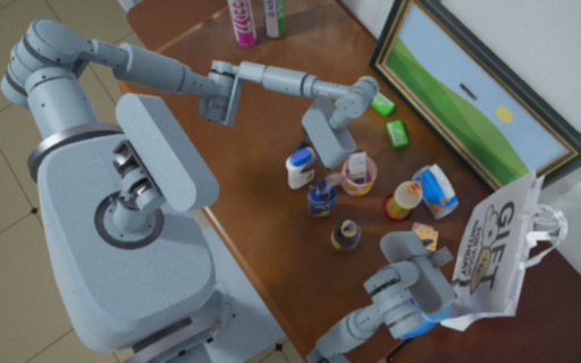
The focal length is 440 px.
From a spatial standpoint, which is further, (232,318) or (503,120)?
(232,318)

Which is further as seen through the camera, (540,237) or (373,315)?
(540,237)

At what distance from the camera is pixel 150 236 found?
61.5cm

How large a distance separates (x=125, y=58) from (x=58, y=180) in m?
0.341

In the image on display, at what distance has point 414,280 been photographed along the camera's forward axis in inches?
29.62

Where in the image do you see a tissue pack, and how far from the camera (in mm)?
(434, 183), 1227 mm

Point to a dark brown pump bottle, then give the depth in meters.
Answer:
(346, 241), 1.143 meters

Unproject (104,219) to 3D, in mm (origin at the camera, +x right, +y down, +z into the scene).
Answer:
(-252, 52, 595)

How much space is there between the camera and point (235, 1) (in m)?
1.266

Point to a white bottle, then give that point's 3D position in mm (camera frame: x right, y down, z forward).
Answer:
(295,171), at (14, -26, 1161)

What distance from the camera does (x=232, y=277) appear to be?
165.1 centimetres

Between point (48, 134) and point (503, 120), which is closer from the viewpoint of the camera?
point (48, 134)

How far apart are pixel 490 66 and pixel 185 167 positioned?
864 millimetres

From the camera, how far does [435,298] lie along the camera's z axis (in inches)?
29.93

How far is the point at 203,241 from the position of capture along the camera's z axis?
637 mm

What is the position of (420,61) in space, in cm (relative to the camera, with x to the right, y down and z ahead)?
(37.2, -34.3, 125.6)

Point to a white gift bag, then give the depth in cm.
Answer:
(489,270), 99.8 cm

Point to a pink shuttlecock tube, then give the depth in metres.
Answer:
(242, 27), 1.380 metres

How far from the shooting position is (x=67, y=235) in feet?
1.858

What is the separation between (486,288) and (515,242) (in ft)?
0.423

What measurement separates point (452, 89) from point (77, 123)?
3.120 feet

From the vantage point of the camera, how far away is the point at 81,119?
2.353ft
